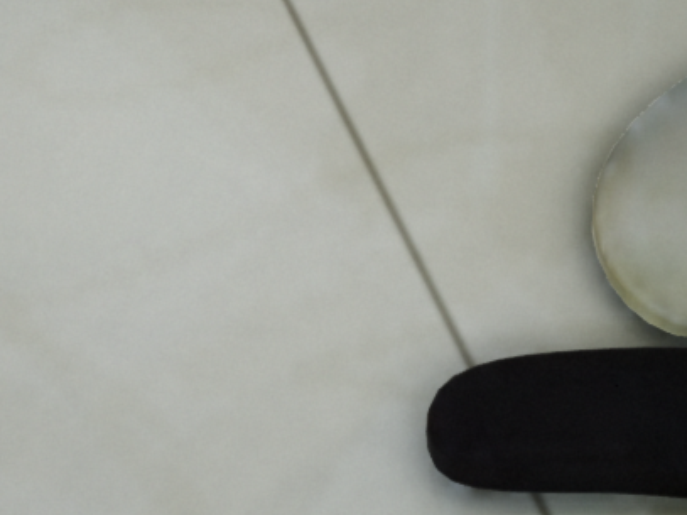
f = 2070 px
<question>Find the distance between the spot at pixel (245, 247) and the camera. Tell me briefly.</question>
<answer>Roughly 22.1 inches from the viewpoint.</answer>
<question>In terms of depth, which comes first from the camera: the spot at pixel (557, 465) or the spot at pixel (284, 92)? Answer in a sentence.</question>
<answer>The spot at pixel (557, 465) is nearer.</answer>
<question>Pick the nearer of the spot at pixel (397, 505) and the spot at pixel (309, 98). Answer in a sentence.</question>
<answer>The spot at pixel (397, 505) is nearer the lens.</answer>
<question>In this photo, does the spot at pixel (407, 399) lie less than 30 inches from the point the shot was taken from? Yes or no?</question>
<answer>Yes</answer>
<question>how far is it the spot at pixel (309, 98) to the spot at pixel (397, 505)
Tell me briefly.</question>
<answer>approx 5.5 inches</answer>
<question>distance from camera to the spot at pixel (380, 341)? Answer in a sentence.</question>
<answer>It's 21.2 inches away.</answer>
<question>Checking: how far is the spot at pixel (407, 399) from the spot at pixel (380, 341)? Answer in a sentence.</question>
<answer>I get 0.8 inches.</answer>
